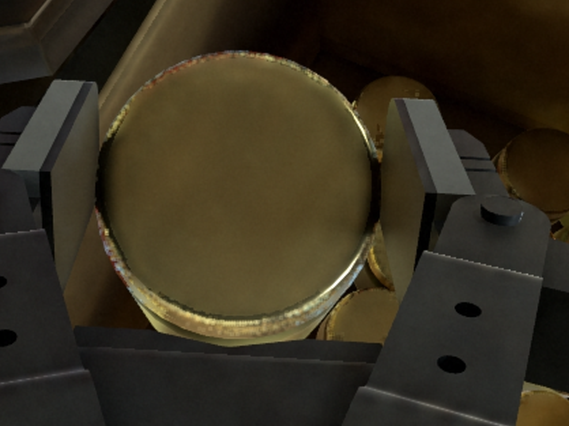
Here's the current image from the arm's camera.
**Question:** Give me the depth of pixel 0,263. Round it. Reply in plain English.
**Answer:** Relative to the camera, pixel 0,263 sits at a depth of 9 centimeters.

**Question:** Give me the depth of pixel 535,36. Round it. Reply in plain English.
**Answer:** Relative to the camera, pixel 535,36 sits at a depth of 48 centimeters.

**Question:** Give me the depth of pixel 319,370. Round it. Reply in plain English.
**Answer:** Relative to the camera, pixel 319,370 sits at a depth of 9 centimeters.

**Question:** Give me the depth of pixel 415,365. Round it. Reply in plain English.
**Answer:** Relative to the camera, pixel 415,365 sits at a depth of 8 centimeters.

**Question:** Give me the depth of pixel 52,362. Round it. Reply in plain English.
**Answer:** Relative to the camera, pixel 52,362 sits at a depth of 8 centimeters.

**Question:** Give me the depth of pixel 418,274. Round it. Reply in plain English.
**Answer:** Relative to the camera, pixel 418,274 sits at a depth of 9 centimeters.

**Question:** Depth to pixel 36,75, please. Round it. Reply in plain English.
**Answer:** In camera coordinates, pixel 36,75 has a depth of 42 centimeters.

**Question:** Let me check the distance from pixel 415,365 to pixel 319,370. Round it. Reply in plain English.
**Answer:** distance from pixel 415,365 to pixel 319,370 is roughly 1 centimeter

